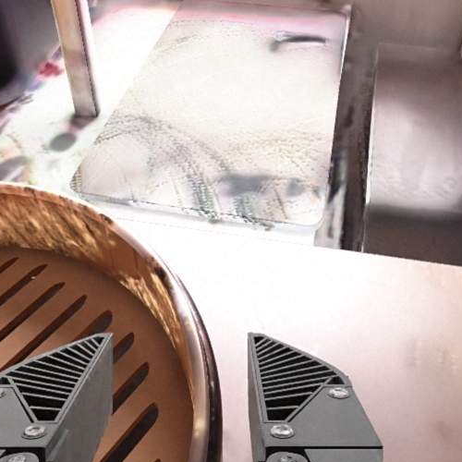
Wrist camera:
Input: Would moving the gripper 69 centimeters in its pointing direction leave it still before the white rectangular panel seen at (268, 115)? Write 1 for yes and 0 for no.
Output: 0
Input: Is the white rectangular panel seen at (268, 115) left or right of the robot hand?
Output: right
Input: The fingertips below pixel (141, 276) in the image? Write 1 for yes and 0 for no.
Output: 1
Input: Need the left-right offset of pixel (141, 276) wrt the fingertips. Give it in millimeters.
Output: left: 25
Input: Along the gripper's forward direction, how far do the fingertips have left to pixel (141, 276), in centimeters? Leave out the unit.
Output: 4.7
